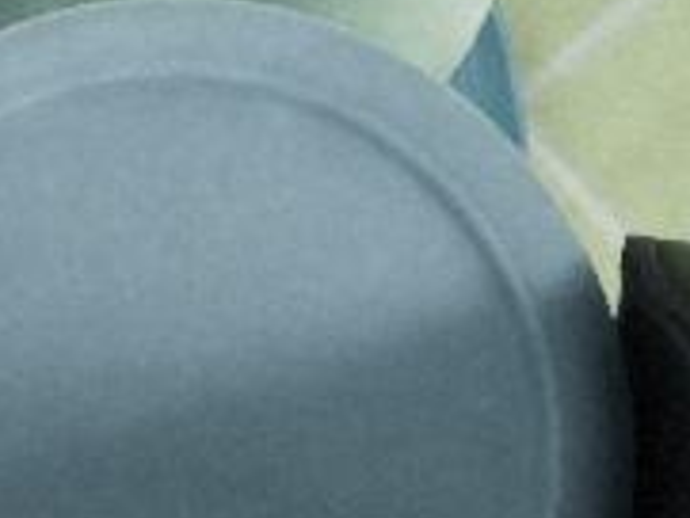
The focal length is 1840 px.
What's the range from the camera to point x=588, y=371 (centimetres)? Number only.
11.2

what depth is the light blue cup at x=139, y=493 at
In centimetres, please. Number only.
11.0

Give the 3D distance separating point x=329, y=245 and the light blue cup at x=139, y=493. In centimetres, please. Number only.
1.9

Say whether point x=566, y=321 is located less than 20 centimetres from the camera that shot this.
yes

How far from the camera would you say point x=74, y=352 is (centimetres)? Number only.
11.1

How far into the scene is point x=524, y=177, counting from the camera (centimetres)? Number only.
11.5

